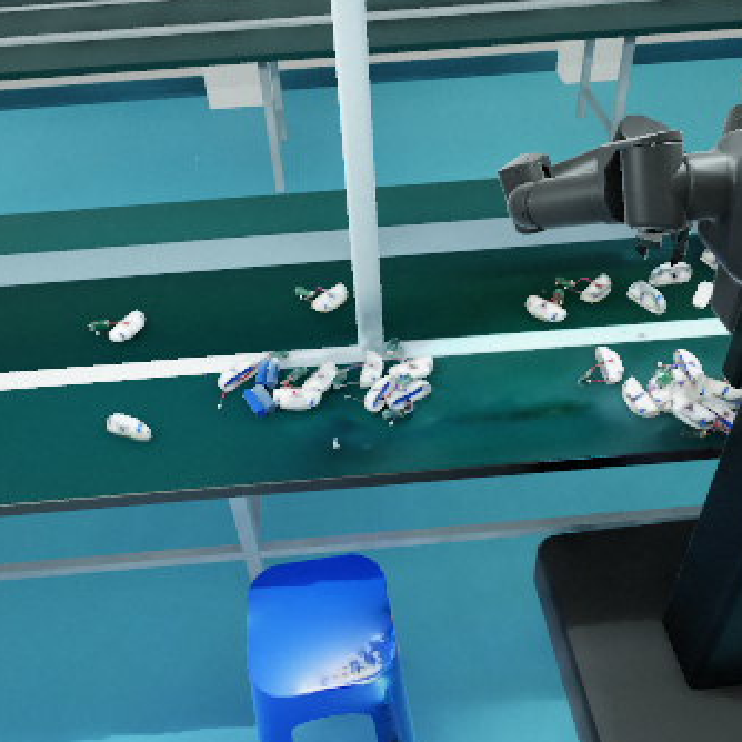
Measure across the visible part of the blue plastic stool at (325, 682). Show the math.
Actual size ≈ 28.3 cm
Edges: (251, 695), (401, 669)
Apparent size = √((401 − 251)² + (695 − 669)²) = 152 px
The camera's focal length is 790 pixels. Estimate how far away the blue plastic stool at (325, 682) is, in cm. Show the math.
Distance from the camera = focal length × actual size ÷ apparent size = 790 × 28.3 ÷ 152 = 147.1 cm
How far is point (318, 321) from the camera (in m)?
1.796
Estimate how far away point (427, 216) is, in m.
2.114
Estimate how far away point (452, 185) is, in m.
2.232
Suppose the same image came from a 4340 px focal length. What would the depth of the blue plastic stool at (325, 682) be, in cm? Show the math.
Distance from the camera = focal length × actual size ÷ apparent size = 4340 × 28.3 ÷ 152 = 808.0 cm
